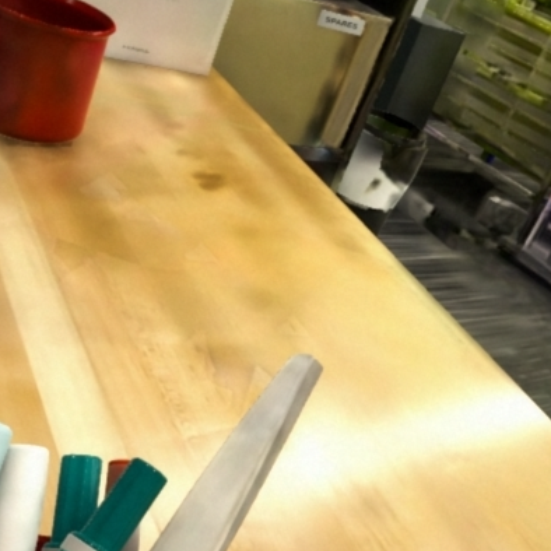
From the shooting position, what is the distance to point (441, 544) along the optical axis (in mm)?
352

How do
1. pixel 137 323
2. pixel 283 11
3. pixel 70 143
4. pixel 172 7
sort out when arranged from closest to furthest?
pixel 137 323 < pixel 70 143 < pixel 172 7 < pixel 283 11

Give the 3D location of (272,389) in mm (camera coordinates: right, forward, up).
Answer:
(-1, 213, -28)

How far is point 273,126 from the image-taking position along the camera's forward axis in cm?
151.2

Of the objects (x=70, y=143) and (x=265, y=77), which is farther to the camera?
(x=265, y=77)

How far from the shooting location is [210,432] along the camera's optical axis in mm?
361

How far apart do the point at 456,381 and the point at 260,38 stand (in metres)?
1.023

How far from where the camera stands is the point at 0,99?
1.717ft

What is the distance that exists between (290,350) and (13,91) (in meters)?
0.241

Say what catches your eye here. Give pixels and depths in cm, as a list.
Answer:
- red mug [39, 84]: 52.0 cm

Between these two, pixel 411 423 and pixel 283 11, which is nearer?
pixel 411 423

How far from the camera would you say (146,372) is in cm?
38.1

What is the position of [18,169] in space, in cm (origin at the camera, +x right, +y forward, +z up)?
(-15.4, 50.8, 6.3)

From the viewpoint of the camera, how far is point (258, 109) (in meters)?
1.469

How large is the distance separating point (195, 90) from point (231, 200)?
224 millimetres

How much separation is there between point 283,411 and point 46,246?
270 millimetres

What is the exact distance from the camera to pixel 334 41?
1.479 meters

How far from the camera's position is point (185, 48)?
2.576 ft
